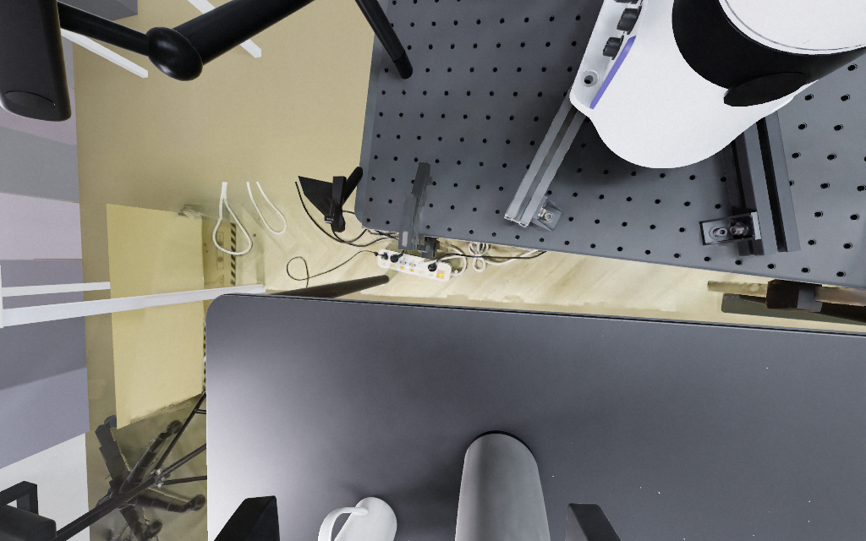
[INFO] the white mug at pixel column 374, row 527 vertical alignment error from the gripper axis, hand camera (m): 0.320 down
[INFO] the white mug L-R distance from jaws (m): 0.076 to the left
[INFO] fingertip proximity the spot at pixel column 517, row 62 or the spot at pixel column 536, row 407: spot at pixel column 536, row 407
[INFO] the white mug depth along approach from fingertips (m): 0.257
[INFO] the spot at pixel column 595, row 104 left or right of hand: right
